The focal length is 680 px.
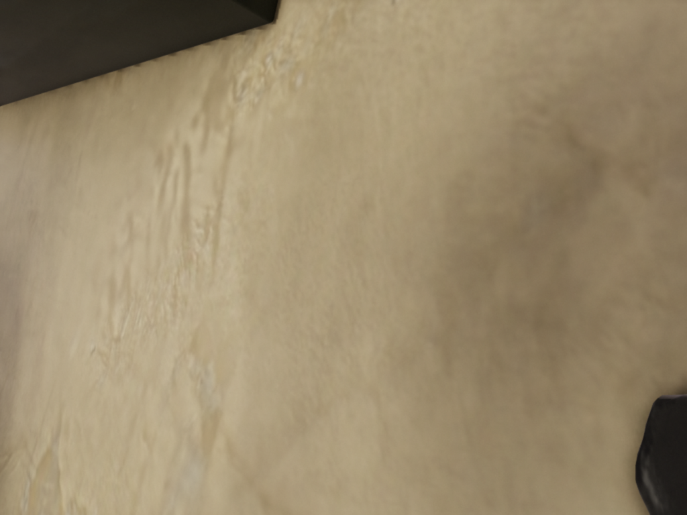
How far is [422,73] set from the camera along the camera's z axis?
0.14 metres

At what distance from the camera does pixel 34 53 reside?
0.816ft

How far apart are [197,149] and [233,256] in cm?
4.2

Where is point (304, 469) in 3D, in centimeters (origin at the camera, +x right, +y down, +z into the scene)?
(-0.8, 4.3, 13.7)

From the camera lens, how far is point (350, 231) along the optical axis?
14.4 cm

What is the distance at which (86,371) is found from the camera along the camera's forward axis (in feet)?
0.70

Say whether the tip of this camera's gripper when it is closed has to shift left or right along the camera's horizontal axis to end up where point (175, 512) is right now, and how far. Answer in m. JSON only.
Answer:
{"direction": "left", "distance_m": 0.037}

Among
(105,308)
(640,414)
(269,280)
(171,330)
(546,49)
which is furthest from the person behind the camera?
(105,308)

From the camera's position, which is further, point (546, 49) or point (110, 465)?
point (110, 465)

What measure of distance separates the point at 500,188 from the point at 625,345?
3.5 centimetres

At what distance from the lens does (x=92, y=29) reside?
21.2 centimetres

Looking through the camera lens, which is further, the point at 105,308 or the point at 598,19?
the point at 105,308

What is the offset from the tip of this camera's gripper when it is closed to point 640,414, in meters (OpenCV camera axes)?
(0.045, 0.008, 0.013)

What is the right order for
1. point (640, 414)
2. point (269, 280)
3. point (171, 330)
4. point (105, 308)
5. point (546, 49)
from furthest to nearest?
point (105, 308) → point (171, 330) → point (269, 280) → point (546, 49) → point (640, 414)

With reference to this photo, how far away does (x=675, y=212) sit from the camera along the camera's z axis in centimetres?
9.7

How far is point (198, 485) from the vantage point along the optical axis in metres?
0.16

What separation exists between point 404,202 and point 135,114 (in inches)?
5.22

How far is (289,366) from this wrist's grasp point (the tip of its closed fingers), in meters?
0.07

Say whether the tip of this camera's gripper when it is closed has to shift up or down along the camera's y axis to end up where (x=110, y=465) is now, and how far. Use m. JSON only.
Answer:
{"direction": "down", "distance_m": 0.044}

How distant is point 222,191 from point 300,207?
1.34 inches

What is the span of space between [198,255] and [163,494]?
6.1cm

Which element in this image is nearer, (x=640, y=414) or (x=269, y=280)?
(x=640, y=414)

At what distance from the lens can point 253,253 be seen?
0.545ft

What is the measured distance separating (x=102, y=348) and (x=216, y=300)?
5.9cm

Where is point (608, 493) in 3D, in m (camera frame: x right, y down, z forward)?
(0.037, 0.033, 0.095)

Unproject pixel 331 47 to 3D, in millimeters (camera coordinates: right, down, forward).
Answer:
(-3, -50, 163)

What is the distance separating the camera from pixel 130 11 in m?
0.19
